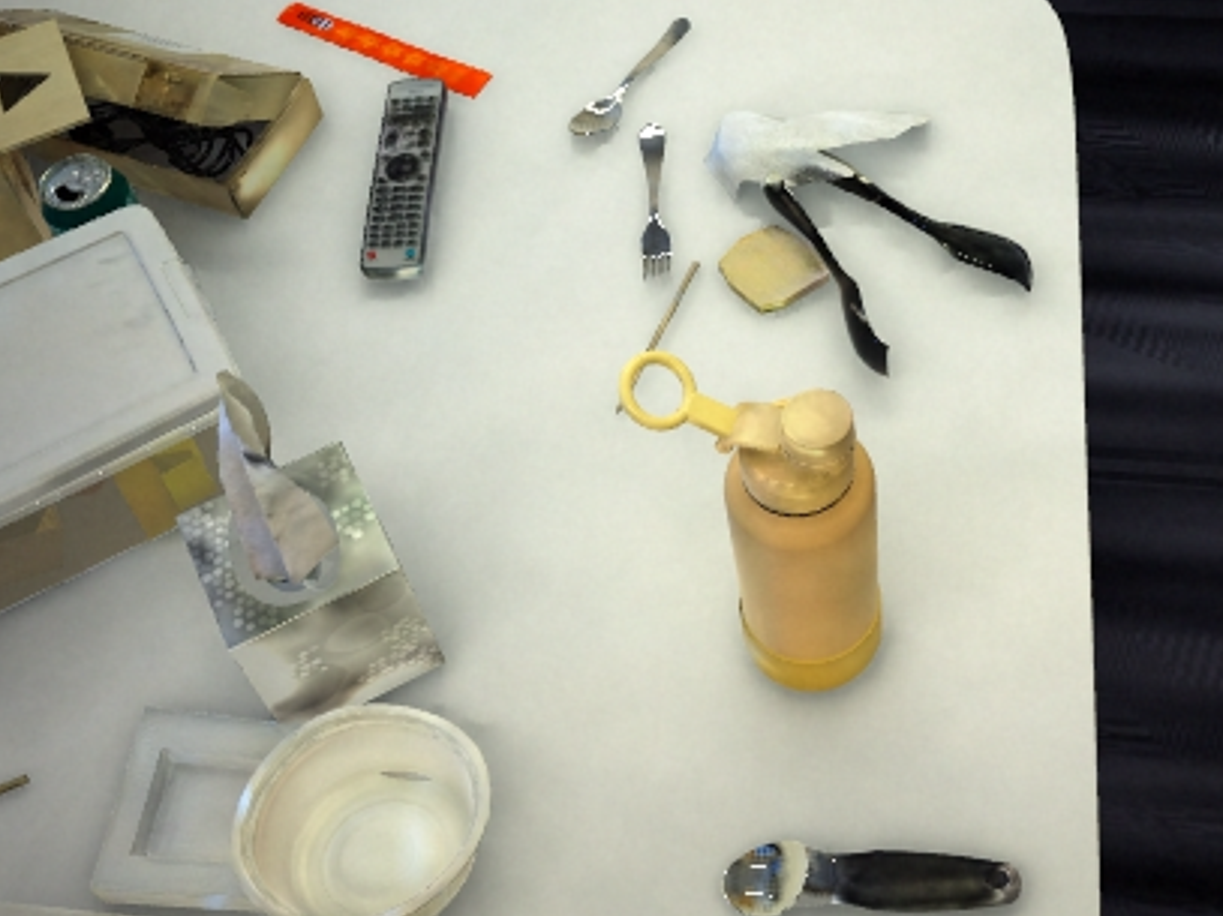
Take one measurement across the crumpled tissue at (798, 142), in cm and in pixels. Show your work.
True size: about 18.9 cm
Endpoints: (700, 160), (930, 120)
Size in pixels = sqrt((930 - 700)^2 + (160 - 120)^2) = 233 px
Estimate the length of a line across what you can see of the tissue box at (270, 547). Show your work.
True size: about 11.2 cm
Endpoints: (201, 580), (369, 500)
Size in pixels = sqrt((369 - 201)^2 + (580 - 500)^2) = 186 px
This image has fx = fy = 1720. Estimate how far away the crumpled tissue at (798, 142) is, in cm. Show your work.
Distance = focal length * true size / size in pixels = 1720 * 18.9 / 233 = 139.5 cm
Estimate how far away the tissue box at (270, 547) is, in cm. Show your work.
Distance = focal length * true size / size in pixels = 1720 * 11.2 / 186 = 103.6 cm
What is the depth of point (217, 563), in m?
1.064
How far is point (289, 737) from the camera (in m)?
1.054
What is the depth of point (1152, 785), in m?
1.854
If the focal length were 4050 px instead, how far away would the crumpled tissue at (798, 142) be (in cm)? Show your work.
Distance = focal length * true size / size in pixels = 4050 * 18.9 / 233 = 328.5 cm
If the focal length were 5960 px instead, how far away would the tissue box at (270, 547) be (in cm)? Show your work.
Distance = focal length * true size / size in pixels = 5960 * 11.2 / 186 = 358.9 cm
